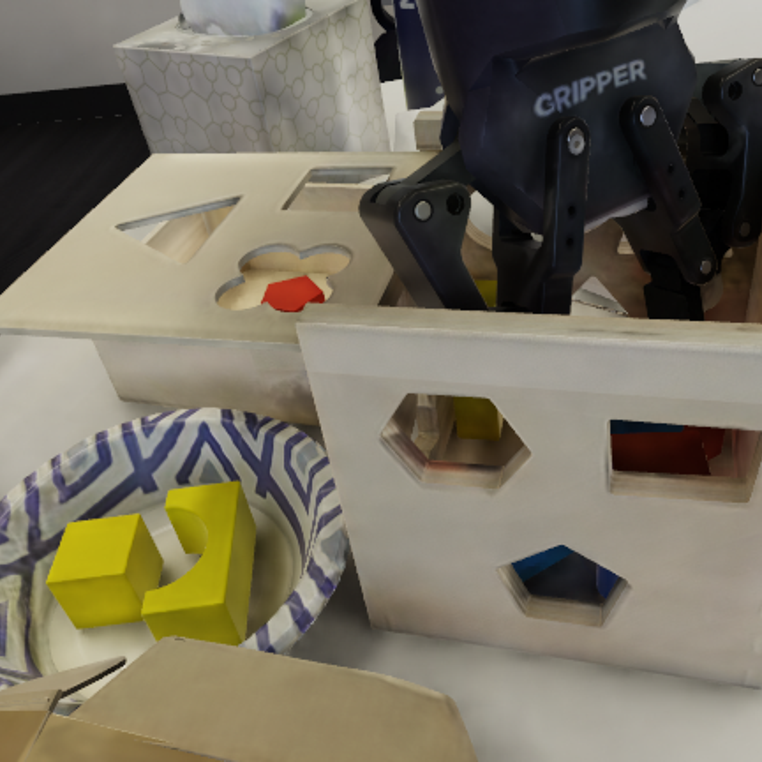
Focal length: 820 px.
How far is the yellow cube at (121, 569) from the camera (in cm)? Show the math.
Actual size ≈ 4.5 cm
Endpoints: (47, 579), (162, 564)
Apparent size = sqrt((162 - 47)^2 + (579 - 564)^2) = 116 px
Depth = focal length * actual size / apparent size = 820 * 4.5 / 116 = 31.8 cm
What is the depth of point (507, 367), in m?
0.208
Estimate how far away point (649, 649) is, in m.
0.270
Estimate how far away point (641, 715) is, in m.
0.269
